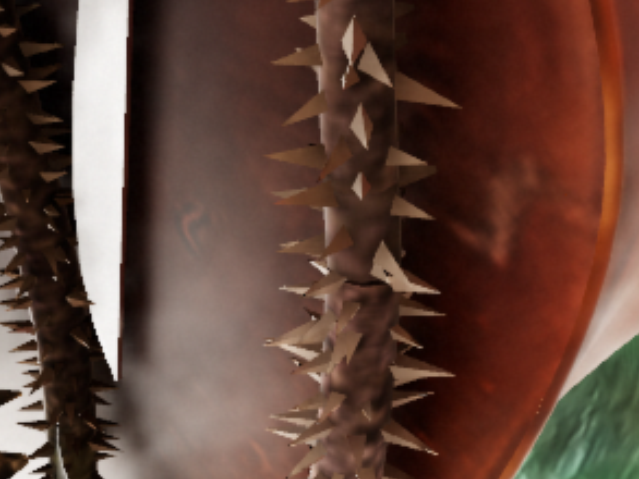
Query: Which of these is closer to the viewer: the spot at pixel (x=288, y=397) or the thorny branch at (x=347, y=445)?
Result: thorny branch at (x=347, y=445)
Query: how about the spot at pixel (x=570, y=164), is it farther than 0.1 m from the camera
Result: yes
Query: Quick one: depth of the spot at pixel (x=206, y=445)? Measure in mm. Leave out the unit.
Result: 302
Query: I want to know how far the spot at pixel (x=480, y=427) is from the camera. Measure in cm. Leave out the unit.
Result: 22
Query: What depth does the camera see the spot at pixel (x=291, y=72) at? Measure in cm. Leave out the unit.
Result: 22
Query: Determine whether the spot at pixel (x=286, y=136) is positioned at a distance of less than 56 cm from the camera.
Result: yes
